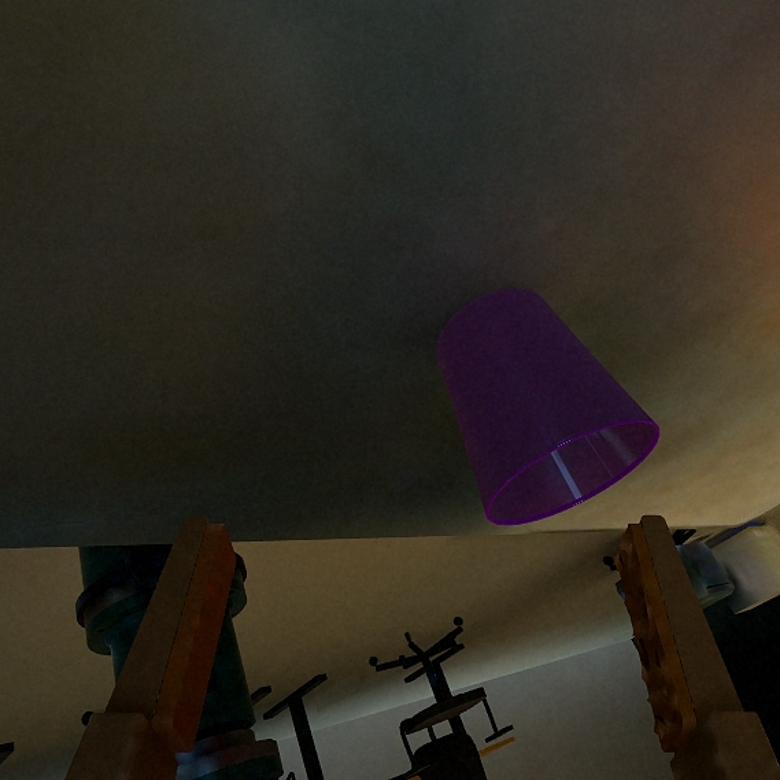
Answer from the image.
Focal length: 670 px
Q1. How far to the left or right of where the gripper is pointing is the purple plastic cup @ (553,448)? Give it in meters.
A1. Right: 0.047 m.

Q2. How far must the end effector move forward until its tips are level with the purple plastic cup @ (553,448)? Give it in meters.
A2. 0.089 m.

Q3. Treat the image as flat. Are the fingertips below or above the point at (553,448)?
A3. Below.

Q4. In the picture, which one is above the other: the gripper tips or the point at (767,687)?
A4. The gripper tips.

